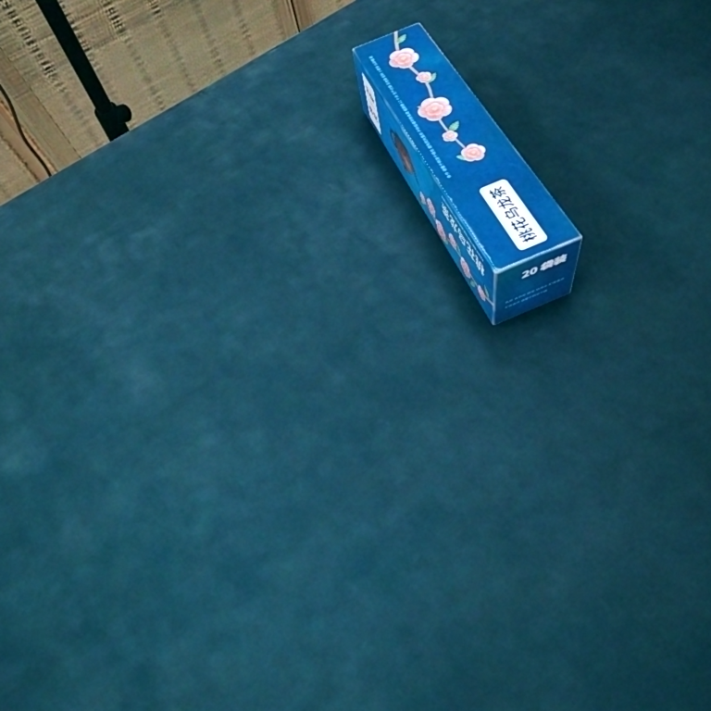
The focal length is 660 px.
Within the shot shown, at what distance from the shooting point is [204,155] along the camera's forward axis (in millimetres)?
496

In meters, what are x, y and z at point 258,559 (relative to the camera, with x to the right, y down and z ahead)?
(-0.050, 0.105, 0.340)

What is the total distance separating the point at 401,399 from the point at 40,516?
8.45 inches

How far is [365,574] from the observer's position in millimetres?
327

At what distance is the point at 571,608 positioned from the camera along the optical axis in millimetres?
304

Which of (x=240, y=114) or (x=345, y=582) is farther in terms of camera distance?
(x=240, y=114)

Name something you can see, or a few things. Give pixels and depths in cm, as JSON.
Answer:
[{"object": "long blue box", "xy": [421, 126], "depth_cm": 39.7}]

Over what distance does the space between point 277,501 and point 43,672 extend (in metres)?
0.14

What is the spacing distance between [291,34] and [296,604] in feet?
3.72

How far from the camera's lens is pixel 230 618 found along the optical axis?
32.8 centimetres

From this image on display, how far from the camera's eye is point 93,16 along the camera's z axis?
1002 mm

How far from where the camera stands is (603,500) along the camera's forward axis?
0.33m

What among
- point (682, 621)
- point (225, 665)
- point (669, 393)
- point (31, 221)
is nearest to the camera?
point (682, 621)

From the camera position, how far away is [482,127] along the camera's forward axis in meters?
0.39

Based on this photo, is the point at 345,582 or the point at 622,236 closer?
the point at 345,582

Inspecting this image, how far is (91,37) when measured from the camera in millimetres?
1020

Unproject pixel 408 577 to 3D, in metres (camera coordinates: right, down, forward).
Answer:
(0.026, 0.109, 0.323)

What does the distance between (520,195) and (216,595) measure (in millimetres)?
265
